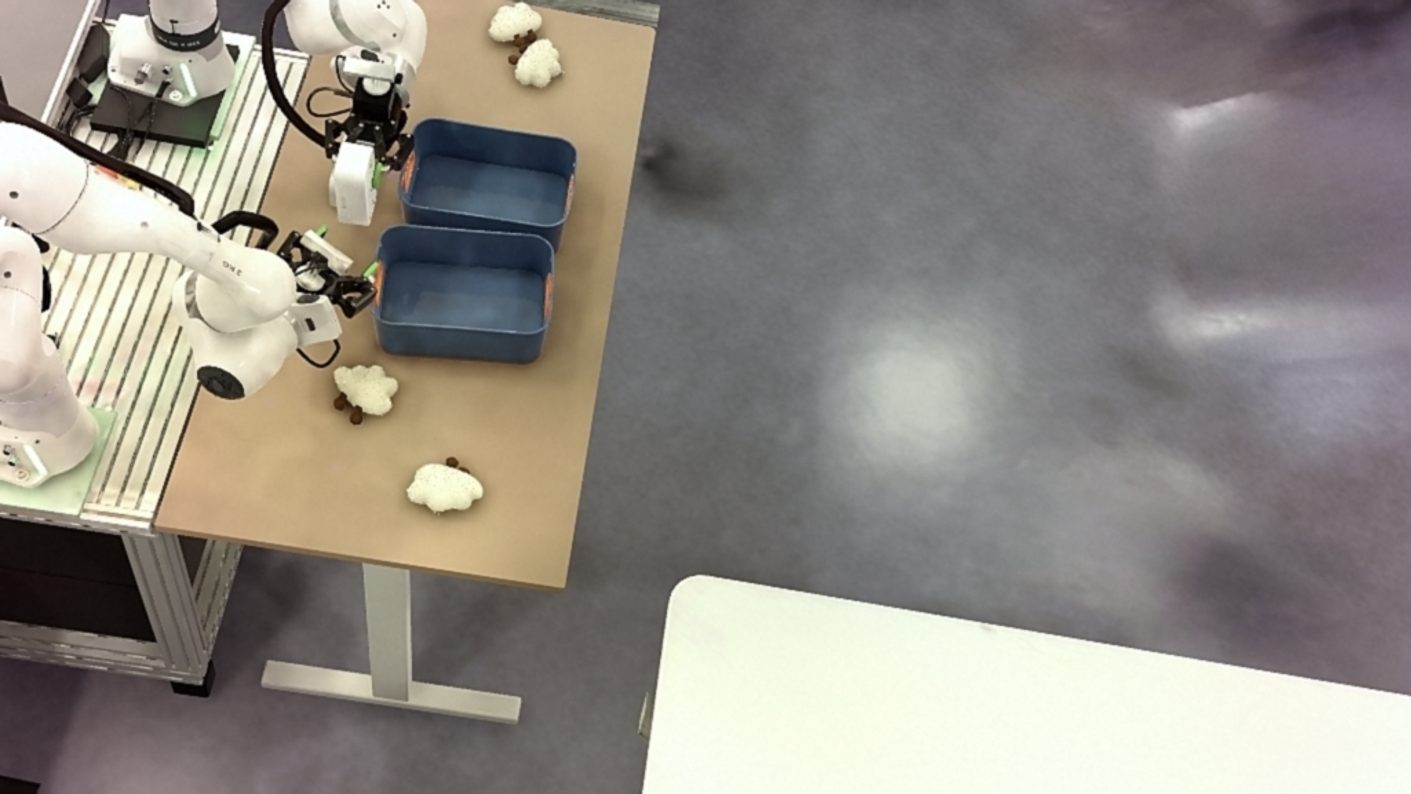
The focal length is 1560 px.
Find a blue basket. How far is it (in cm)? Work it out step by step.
Location: (441, 286)
Edge pixels: (457, 359), (466, 230)
Apparent size = √((466 − 457)² + (359 − 230)²) = 129 px
True size ≈ 21.4 cm
Depth = focal length × true size ÷ apparent size = 1560 × 21.4 ÷ 129 = 258.8 cm
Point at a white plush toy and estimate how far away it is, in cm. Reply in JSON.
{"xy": [372, 399], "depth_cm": 237.5}
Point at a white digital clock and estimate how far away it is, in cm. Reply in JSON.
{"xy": [353, 208], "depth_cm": 238.8}
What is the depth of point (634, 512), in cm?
338.5
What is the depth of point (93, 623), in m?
2.868
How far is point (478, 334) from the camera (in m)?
2.414
